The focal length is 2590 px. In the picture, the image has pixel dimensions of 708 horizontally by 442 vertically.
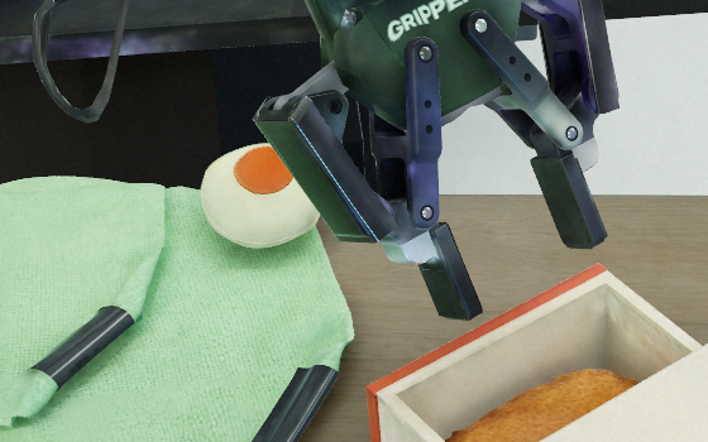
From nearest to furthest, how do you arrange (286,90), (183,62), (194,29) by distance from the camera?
(194,29)
(183,62)
(286,90)

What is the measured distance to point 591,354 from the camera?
3.413 feet

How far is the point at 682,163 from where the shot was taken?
2.282 meters

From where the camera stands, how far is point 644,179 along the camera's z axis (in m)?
2.267

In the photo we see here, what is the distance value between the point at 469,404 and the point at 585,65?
143 mm

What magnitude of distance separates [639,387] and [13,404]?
0.290 meters

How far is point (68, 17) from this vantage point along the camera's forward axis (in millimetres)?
1285

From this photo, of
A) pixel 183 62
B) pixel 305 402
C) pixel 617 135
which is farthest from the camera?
pixel 617 135

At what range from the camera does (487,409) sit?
1.019 meters

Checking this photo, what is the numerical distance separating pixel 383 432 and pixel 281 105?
0.146 metres

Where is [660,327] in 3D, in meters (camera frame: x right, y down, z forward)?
(0.118, 0.041, 1.000)

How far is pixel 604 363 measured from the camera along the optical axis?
1049mm

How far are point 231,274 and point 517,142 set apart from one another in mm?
1165

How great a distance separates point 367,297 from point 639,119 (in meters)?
1.207

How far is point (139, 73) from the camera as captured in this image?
55.07 inches

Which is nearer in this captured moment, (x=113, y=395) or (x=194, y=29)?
(x=113, y=395)

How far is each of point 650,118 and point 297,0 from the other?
108.2 centimetres

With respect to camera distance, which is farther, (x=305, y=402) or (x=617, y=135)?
(x=617, y=135)

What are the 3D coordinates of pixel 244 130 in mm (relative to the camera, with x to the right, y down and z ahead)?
(-86, -71, 2042)

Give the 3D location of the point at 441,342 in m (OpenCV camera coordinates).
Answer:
(0.038, 0.053, 1.131)

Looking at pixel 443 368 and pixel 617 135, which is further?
pixel 617 135

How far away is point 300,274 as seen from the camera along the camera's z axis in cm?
116.4

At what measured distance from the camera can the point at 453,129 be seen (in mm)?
2324
